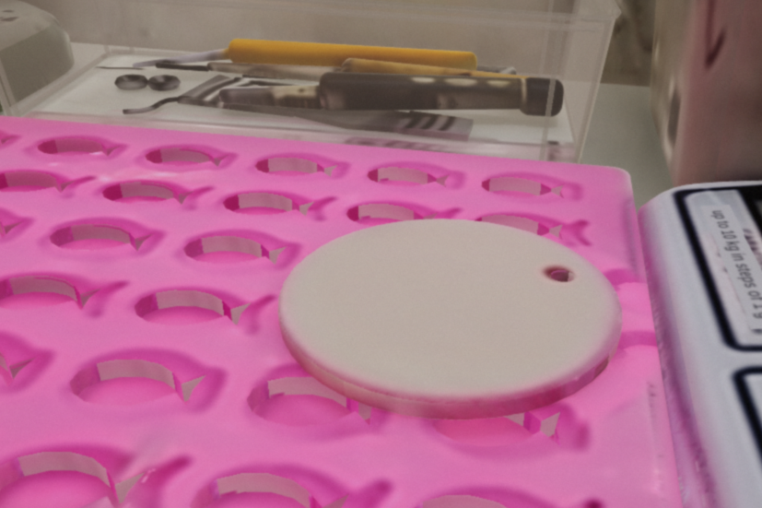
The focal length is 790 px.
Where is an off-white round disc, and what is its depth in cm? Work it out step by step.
Pixel: (358, 315)
Edge pixels: (278, 312), (621, 325)
Size in the image = √((621 − 278)² + (325 − 312)²) = 343 px
Physical size ≈ 6.2 cm
Depth = focal length × physical size / size in the image = 790 × 6.2 / 343 = 14.3 cm
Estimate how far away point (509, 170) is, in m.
0.212
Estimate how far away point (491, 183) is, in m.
0.208
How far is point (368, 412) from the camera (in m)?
0.131
